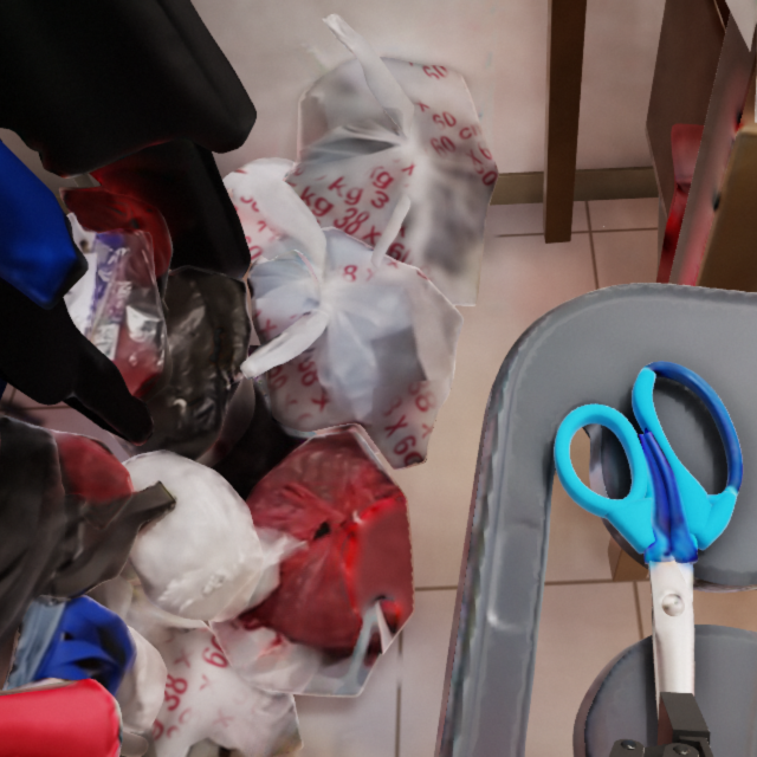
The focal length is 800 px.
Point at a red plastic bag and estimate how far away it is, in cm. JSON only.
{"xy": [353, 584], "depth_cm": 105.9}
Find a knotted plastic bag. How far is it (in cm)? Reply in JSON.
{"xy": [309, 319], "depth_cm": 106.5}
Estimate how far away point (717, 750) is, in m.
0.27
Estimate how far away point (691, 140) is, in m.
0.67
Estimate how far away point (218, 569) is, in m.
0.94
